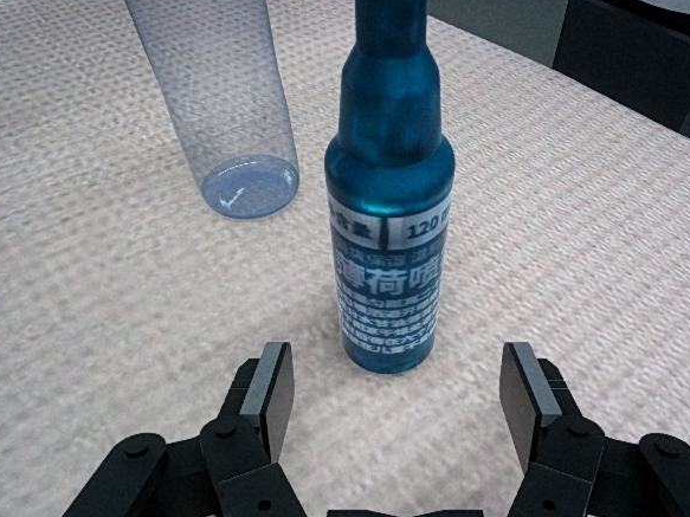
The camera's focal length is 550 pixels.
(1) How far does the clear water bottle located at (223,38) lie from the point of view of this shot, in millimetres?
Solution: It's 222 mm away.
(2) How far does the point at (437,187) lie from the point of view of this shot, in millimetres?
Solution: It's 159 mm away.
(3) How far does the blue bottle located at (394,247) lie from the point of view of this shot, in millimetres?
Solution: It's 169 mm away.
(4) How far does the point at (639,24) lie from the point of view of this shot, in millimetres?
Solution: It's 445 mm away.
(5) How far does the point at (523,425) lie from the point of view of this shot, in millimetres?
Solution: It's 140 mm away.
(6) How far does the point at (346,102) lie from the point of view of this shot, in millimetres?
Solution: It's 150 mm away.
